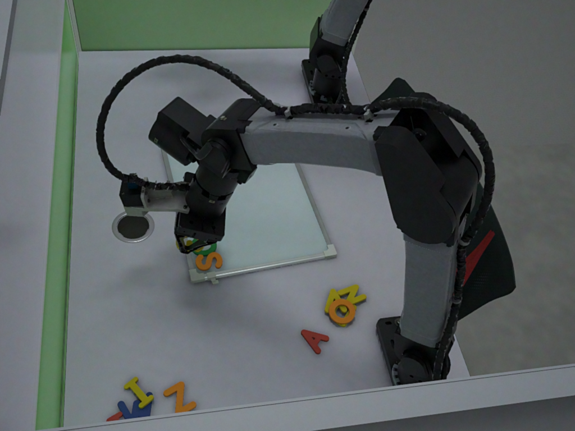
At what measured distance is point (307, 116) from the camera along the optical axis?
25.62 inches

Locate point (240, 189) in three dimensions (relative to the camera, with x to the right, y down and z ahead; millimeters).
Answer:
(-84, -47, 1087)

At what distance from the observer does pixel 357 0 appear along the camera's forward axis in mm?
1057

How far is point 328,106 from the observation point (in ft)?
2.060

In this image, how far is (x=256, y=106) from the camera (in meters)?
0.704

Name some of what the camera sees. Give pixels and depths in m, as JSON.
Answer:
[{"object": "red letter", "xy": [322, 338], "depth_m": 0.926}]

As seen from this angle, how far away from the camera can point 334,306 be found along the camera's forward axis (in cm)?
95.1

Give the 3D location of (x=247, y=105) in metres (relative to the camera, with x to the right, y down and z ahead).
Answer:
(-0.047, -0.129, 0.715)

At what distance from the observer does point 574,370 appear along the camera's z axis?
49.6cm

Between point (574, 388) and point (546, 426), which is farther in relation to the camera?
point (546, 426)

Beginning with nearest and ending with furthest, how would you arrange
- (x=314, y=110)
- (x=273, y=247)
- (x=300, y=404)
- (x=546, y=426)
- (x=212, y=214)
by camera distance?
(x=300, y=404)
(x=546, y=426)
(x=314, y=110)
(x=212, y=214)
(x=273, y=247)

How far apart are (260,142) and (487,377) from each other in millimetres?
342

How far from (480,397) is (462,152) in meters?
0.256

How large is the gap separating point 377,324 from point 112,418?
406 millimetres

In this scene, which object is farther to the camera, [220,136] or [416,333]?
[416,333]

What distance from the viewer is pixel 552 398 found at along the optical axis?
0.479 meters

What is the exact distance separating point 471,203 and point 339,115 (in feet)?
0.549

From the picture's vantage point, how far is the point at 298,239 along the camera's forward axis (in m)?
1.034
